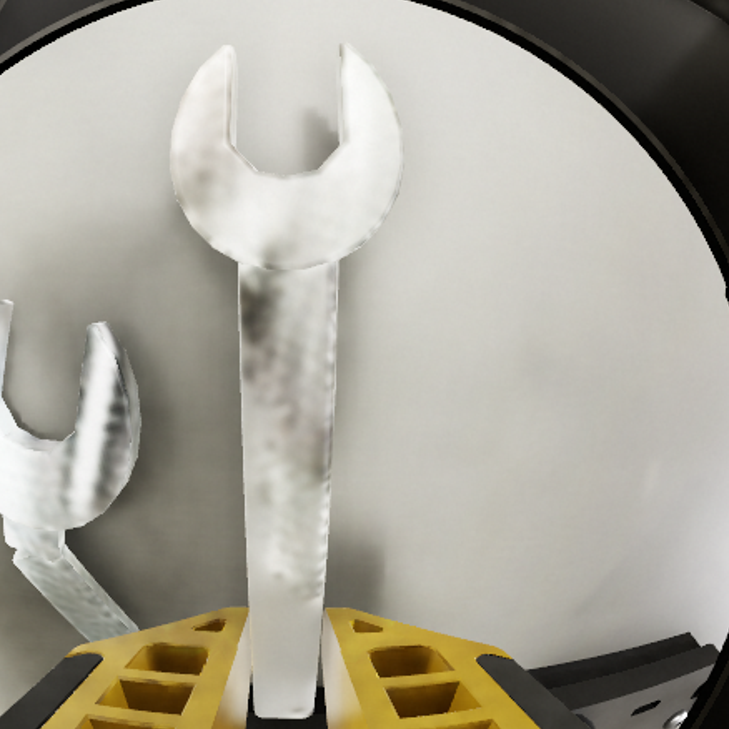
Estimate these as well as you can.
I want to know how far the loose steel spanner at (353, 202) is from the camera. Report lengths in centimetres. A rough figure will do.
The depth is 6 cm.
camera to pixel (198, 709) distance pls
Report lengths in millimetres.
44 mm from the camera.
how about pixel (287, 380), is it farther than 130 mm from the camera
No.
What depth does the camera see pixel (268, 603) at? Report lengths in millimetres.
The depth is 76 mm.
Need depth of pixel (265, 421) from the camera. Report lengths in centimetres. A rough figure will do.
7 cm or so.
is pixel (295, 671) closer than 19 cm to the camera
Yes.
